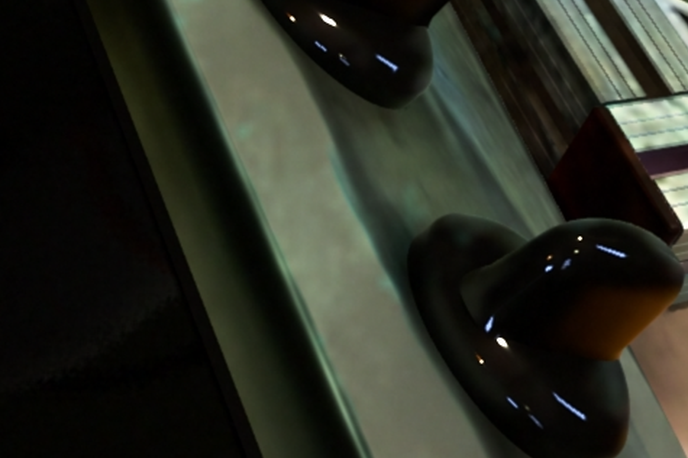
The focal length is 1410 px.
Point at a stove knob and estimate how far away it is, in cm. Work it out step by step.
Pixel: (514, 303)
Endpoints: (489, 421), (561, 224)
Span in the image = sqrt((561 - 489)^2 + (421 - 224)^2) = 210 px
Actual span ≈ 3.0 cm
Depth = focal length * actual span / span in the image = 1410 * 3.0 / 210 = 20.1 cm
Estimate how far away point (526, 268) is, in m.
0.203
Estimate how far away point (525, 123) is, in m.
0.370
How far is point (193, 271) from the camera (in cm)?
18.8
